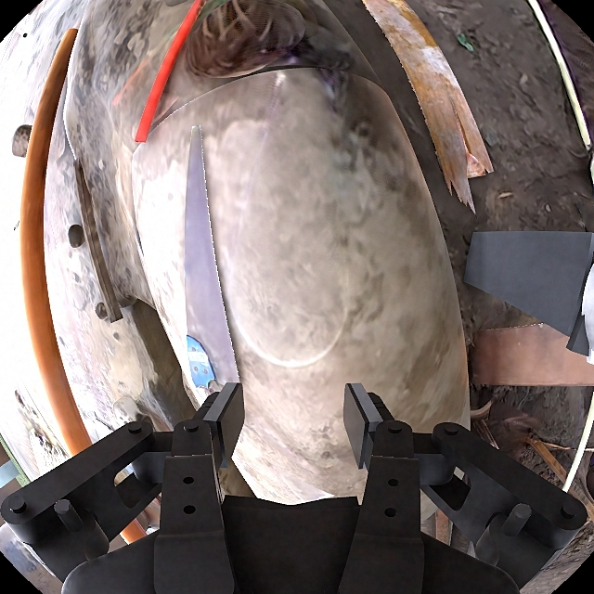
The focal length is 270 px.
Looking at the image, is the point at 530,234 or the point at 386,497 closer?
the point at 386,497

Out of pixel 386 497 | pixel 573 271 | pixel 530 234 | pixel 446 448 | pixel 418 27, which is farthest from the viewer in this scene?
pixel 418 27

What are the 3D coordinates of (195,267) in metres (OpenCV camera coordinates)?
(-0.146, -0.042, 0.368)

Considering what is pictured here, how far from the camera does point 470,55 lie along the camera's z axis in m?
0.439

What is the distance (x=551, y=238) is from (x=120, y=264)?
0.886 meters

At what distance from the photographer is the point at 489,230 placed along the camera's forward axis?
61.1 cm

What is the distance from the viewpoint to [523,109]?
395 mm

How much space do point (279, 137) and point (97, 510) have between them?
1.294 ft

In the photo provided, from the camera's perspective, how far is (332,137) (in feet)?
1.102

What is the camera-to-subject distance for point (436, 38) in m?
0.475

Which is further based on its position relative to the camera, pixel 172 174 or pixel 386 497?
pixel 172 174

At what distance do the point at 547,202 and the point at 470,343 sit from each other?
480 mm

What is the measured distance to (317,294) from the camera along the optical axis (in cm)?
35.4

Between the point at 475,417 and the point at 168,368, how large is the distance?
1.023m

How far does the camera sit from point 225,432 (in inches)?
3.43

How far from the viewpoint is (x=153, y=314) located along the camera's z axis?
73.8 cm

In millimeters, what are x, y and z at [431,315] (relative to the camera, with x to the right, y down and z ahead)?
(220, 30, 405)
